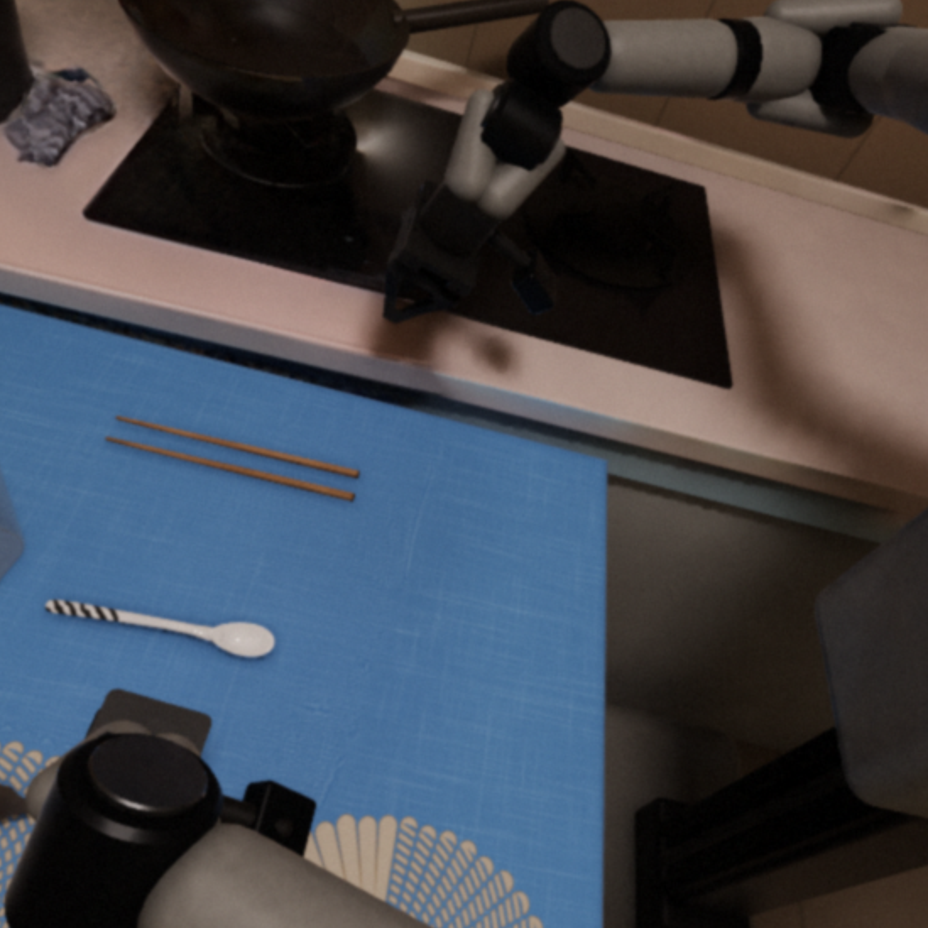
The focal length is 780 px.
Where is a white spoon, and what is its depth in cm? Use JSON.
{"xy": [223, 634], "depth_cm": 62.3}
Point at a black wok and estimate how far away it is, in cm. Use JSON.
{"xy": [269, 9], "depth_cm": 99.1}
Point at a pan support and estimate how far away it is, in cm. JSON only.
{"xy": [633, 256], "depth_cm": 99.8}
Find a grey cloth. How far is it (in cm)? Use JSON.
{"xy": [56, 114], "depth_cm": 88.8}
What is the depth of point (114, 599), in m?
0.63
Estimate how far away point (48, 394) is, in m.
0.73
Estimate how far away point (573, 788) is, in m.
0.62
